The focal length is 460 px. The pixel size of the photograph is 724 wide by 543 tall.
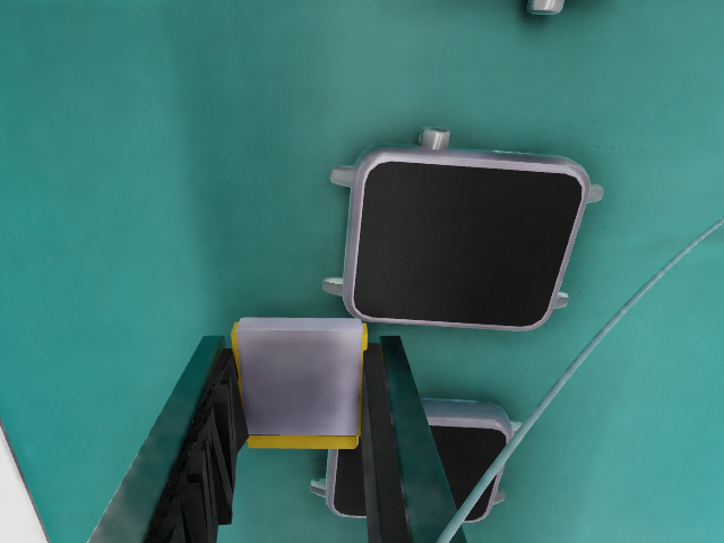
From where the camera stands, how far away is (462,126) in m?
0.098

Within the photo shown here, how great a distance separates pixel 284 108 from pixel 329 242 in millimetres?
31

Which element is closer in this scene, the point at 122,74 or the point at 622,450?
the point at 122,74

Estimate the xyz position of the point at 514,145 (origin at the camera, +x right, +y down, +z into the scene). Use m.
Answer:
(0.032, -0.027, 0.101)

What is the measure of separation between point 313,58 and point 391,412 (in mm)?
68

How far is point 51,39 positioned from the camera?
0.284ft

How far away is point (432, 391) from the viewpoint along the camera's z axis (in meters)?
0.128

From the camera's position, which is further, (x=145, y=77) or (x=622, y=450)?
(x=622, y=450)

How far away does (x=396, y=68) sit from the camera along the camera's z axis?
93 millimetres

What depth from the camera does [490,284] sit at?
10.3 cm

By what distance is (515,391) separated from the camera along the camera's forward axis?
13.0cm

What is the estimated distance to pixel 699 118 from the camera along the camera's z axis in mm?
100

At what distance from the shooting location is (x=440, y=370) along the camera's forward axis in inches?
4.93

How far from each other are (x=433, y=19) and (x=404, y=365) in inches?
2.56

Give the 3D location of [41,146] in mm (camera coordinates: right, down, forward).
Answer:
(-68, -27, 95)

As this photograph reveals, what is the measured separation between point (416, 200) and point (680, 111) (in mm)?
58
